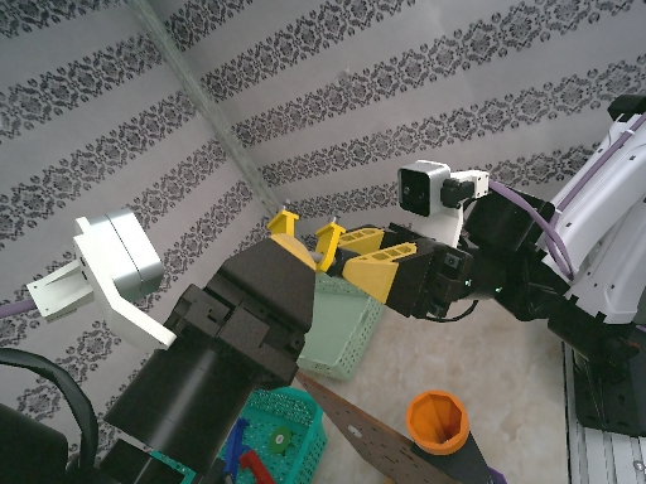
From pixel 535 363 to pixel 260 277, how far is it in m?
0.619

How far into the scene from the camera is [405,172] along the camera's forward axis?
0.310m

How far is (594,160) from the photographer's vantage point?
1.215 ft

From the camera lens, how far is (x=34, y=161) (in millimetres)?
623

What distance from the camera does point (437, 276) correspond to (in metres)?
0.288

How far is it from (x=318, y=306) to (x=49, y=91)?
76.9cm

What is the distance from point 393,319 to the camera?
2.714 feet

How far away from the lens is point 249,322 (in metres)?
0.162

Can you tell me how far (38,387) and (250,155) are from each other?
0.699 meters

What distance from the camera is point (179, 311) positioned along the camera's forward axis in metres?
0.167

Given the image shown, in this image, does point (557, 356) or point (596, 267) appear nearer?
point (596, 267)

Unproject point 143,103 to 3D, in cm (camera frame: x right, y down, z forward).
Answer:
(-41.7, -32.1, 79.3)

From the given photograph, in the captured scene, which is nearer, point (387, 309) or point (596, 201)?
point (596, 201)

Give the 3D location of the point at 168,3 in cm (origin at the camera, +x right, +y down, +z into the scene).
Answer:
(-34.7, -53.7, 76.7)

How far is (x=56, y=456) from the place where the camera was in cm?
11.9

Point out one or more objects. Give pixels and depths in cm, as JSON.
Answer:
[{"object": "wheel", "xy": [275, 446], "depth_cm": 68.3}, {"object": "red elongated bar", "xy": [250, 459], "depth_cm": 67.2}, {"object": "funnel", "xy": [427, 420], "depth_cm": 32.9}]

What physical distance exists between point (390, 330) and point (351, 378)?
14.3 centimetres

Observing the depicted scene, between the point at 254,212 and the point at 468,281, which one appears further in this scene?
the point at 254,212
